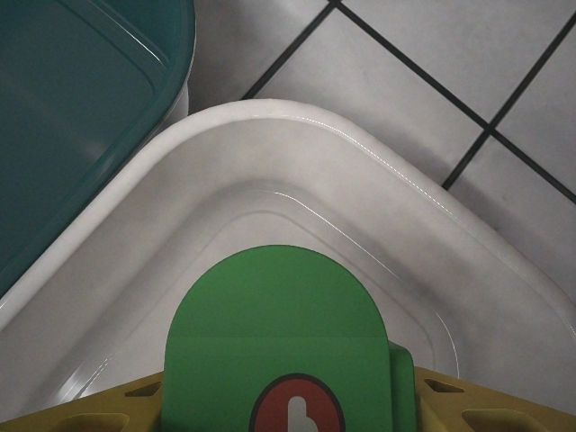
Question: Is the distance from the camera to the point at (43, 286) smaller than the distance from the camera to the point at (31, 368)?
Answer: Yes

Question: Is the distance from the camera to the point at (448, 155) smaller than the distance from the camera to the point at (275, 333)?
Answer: No

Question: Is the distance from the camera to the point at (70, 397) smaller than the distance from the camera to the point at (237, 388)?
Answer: No

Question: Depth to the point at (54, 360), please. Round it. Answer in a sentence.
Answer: The camera is separated from the point at (54, 360) by 15 centimetres.

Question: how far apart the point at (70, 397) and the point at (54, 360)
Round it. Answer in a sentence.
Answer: The segment joining the point at (70, 397) and the point at (54, 360) has a length of 2 centimetres.

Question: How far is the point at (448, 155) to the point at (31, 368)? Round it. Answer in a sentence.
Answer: A string stretched from the point at (448, 155) to the point at (31, 368) would measure 19 centimetres.

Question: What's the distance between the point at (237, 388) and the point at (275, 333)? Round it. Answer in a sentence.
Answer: The distance from the point at (237, 388) to the point at (275, 333) is 1 centimetre.

